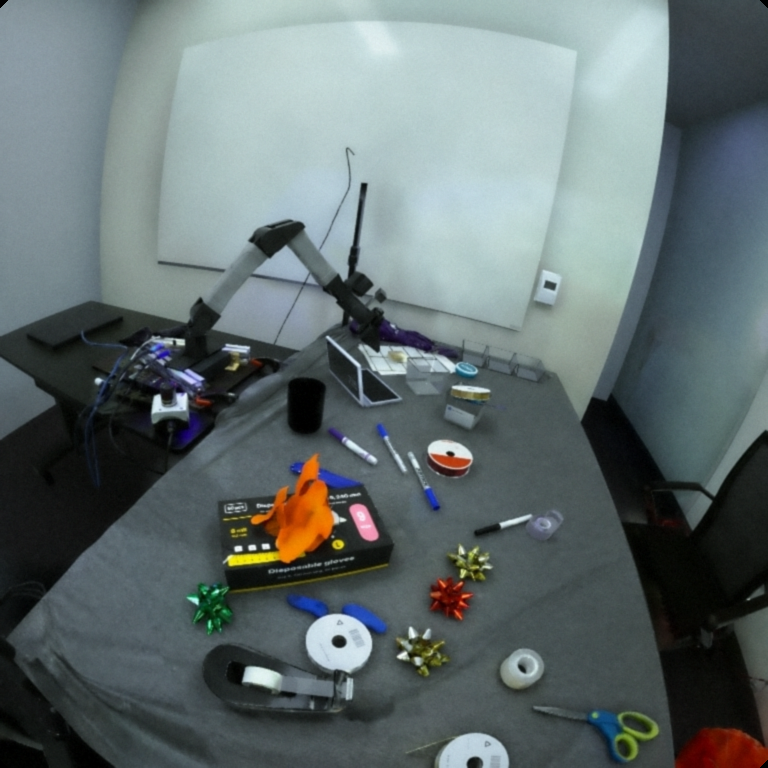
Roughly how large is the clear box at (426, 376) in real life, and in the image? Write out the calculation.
True size ≈ 12.3 cm
Opposite edges: (406, 376), (447, 376)
Size in the image = 447 - 406 = 41 px
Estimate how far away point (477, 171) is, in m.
1.185
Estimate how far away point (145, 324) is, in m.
1.188
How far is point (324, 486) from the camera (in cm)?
52.0
